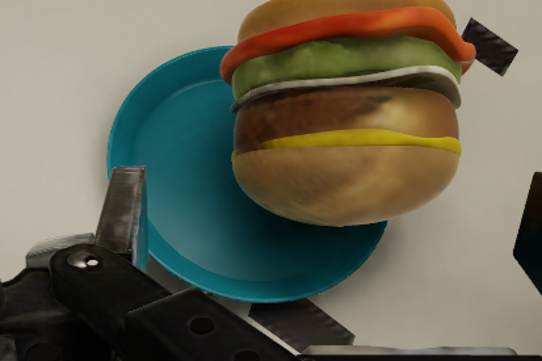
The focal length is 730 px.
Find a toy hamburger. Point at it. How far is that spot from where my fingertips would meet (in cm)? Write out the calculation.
Where the fingertips would meet: at (324, 186), depth ≈ 17.1 cm
Toy hamburger: at (383, 103), depth ≈ 19.3 cm
Ahead = object depth - fingertip depth = 19.3 - 17.1 = 2.2 cm
Right of the fingertips ≈ 2.0 cm
Down from the fingertips ≈ -2.4 cm
Total distance = √(ahead² + right² + down²) = √(2.2² + 2.0² + (-2.4)²) = 3.8 cm
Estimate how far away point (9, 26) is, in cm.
26.8
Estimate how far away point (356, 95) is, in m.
0.19
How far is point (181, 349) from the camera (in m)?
0.09
